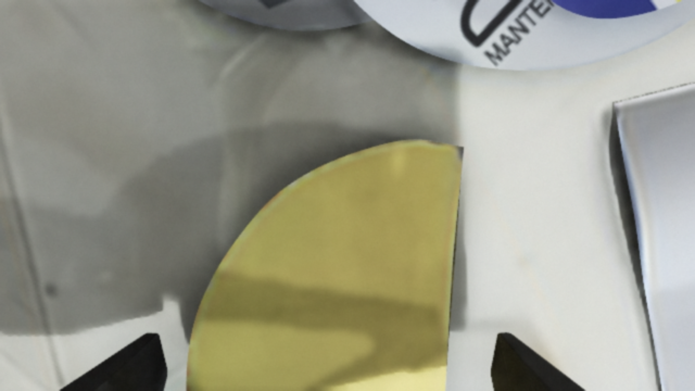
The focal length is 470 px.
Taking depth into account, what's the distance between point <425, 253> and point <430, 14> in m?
Around 0.057 m, point to point.
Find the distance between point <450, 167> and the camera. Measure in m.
The camera is 0.113 m from point <450, 167>.
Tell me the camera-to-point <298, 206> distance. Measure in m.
About 0.107 m.
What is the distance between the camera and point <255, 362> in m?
Roughly 0.114 m from the viewpoint.
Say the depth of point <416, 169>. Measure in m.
About 0.111 m.
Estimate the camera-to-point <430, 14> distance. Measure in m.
0.110 m, roughly.
